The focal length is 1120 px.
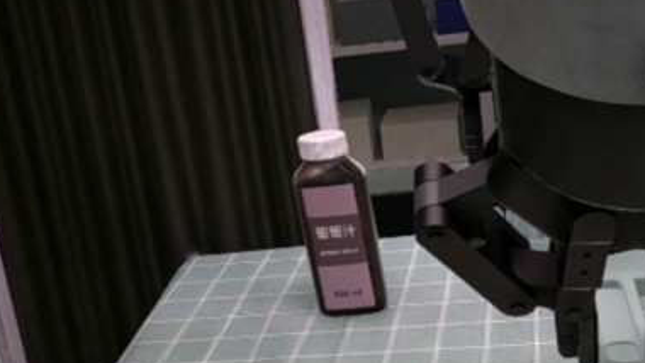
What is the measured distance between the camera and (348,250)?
3.078 feet

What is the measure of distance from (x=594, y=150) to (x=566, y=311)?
0.109 metres

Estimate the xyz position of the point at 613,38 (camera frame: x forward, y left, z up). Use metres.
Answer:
(0.226, -0.059, 0.029)

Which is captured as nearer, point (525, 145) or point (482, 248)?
point (525, 145)

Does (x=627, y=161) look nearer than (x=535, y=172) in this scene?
Yes

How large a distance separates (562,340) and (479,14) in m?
0.168

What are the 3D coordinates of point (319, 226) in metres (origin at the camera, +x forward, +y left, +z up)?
(0.935, 0.002, -0.038)

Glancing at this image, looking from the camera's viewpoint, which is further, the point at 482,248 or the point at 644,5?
the point at 482,248

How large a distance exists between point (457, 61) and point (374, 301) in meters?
0.525

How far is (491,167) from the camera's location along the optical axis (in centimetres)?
31.6

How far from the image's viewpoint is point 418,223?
0.330 metres

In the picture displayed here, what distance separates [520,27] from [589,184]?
2.15 inches

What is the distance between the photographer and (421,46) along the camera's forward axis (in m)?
0.446

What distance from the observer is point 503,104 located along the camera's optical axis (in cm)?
28.6

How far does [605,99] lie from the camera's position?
240mm

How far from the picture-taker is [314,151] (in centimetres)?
91.8

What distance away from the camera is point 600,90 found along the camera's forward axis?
0.783 ft
